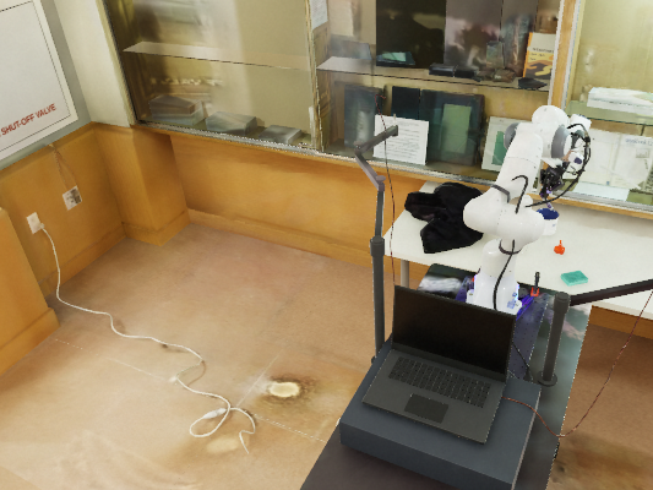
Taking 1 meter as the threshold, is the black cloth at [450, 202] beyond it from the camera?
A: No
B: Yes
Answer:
B: Yes
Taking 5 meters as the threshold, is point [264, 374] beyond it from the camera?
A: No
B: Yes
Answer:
A: No
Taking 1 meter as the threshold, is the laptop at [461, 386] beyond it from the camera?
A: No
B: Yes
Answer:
B: Yes
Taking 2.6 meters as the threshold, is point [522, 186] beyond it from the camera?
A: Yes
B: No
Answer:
B: No
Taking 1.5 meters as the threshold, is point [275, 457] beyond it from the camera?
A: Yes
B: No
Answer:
A: Yes
